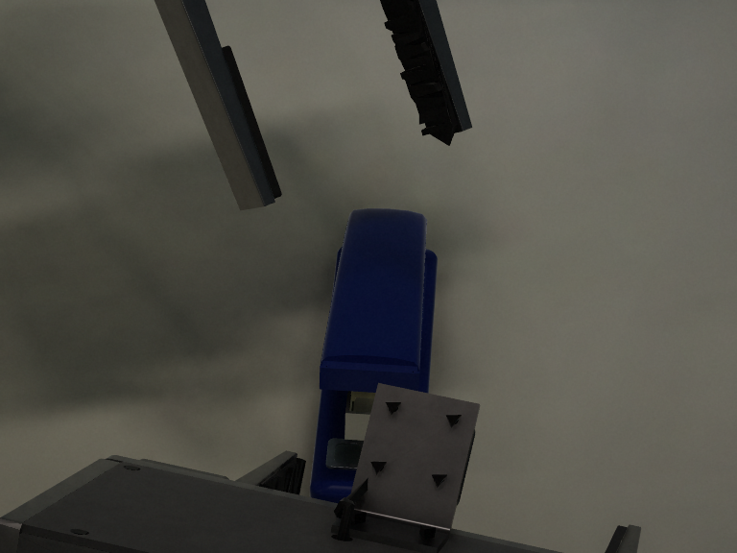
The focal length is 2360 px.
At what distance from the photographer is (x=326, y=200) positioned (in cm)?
87.6

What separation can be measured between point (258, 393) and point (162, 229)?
92 millimetres

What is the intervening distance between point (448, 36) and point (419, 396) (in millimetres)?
368

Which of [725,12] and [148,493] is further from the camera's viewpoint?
[725,12]

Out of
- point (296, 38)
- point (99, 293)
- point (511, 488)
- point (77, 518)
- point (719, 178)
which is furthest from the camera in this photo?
point (296, 38)

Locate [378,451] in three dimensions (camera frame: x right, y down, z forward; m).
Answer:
(0.003, 0.045, 0.606)

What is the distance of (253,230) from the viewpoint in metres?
0.863

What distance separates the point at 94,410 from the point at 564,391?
0.523 feet

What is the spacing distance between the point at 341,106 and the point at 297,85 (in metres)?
0.021

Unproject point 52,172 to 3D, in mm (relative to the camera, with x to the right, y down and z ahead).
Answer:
(-119, -39, 885)

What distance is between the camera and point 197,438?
784 mm

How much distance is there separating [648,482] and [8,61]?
1.060 ft

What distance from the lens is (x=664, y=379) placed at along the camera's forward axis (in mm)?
809

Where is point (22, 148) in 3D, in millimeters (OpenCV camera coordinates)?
(-131, -49, 895)

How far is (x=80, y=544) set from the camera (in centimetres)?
54.5

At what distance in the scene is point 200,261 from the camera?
2.788 feet

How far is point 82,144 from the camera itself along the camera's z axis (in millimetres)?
898

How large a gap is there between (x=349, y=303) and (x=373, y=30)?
0.226 metres

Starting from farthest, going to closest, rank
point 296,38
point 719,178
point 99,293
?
point 296,38 → point 719,178 → point 99,293

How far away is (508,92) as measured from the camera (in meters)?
0.927

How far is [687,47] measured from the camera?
95.2 cm

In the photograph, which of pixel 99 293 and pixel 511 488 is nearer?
pixel 511 488

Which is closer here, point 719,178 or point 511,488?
point 511,488
